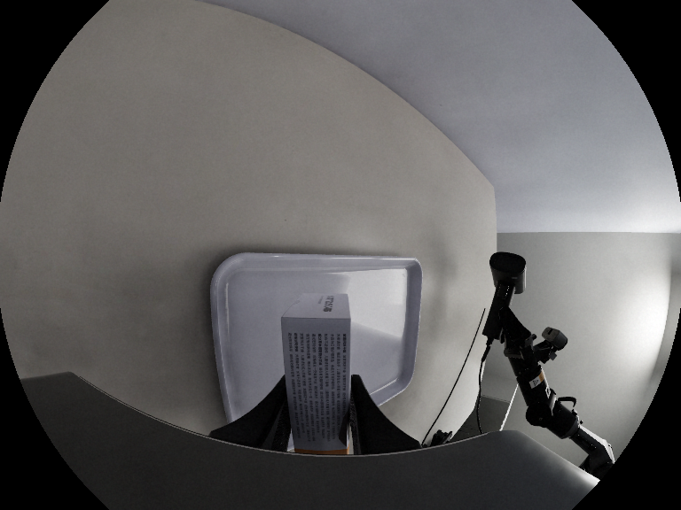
- Need the farther of the surface at (x=181, y=206) and the black barcode scanner at (x=503, y=267) from the camera. Return JSON.
- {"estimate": "black barcode scanner at (x=503, y=267)"}
- Looking at this photo, what's the depth of the surface at (x=474, y=176) (cm)? Return JSON.
- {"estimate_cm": 53.9}
- Which object, the surface at (x=276, y=333) or the surface at (x=197, y=243), has more distance to the camera? Return JSON.
- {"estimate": "surface at (x=276, y=333)"}
- What depth would a depth sensor at the camera report for the surface at (x=229, y=203) (cm)? Return JSON.
- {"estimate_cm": 16.4}
- Please give distance of the surface at (x=542, y=394) from the black barcode scanner at (x=503, y=267). Measure in cm. Return JSON.
- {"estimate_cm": 26.4}
- Between the surface at (x=181, y=206) and the surface at (x=197, y=243), how far is it (cm)? Return JSON.
- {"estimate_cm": 2.9}
- Distance of the surface at (x=276, y=333) relative to the surface at (x=229, y=203) (cm)? Return JSON.
- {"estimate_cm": 11.2}
- Need the closer of the surface at (x=100, y=361) and the surface at (x=542, y=394) to the camera. Return JSON.
- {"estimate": "surface at (x=100, y=361)"}
